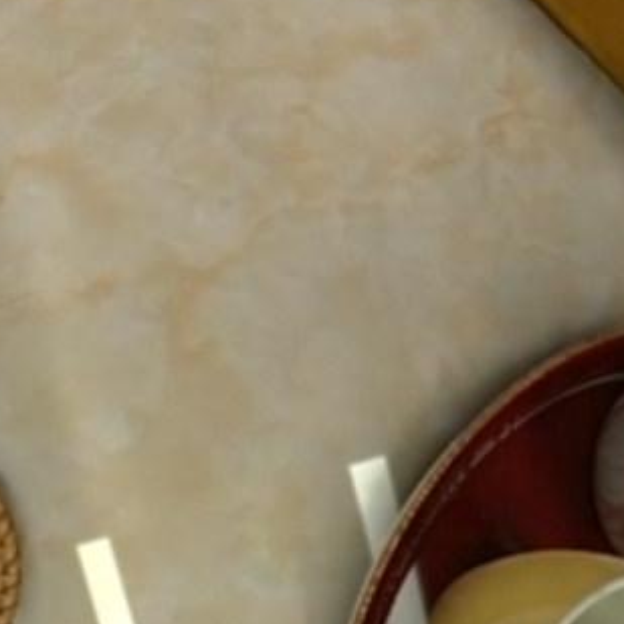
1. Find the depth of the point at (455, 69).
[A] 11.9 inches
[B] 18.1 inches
A
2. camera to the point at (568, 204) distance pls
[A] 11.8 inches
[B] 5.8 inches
A
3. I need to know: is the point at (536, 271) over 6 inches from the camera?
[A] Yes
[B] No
A
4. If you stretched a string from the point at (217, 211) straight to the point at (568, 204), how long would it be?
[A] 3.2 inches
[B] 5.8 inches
B
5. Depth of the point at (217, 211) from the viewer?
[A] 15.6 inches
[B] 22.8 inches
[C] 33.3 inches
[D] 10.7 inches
D
